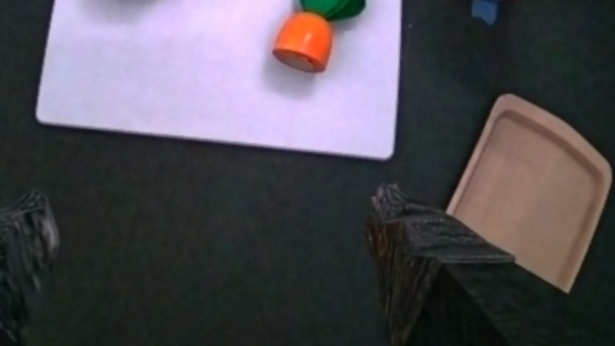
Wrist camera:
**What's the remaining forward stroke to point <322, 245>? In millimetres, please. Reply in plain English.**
Measured along the approach axis, the fingertips are short of point <322, 245> by 166 millimetres.

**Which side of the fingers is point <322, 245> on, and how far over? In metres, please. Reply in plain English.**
For the fingers to line up with point <322, 245>, the hand should shift 0.063 metres to the right.

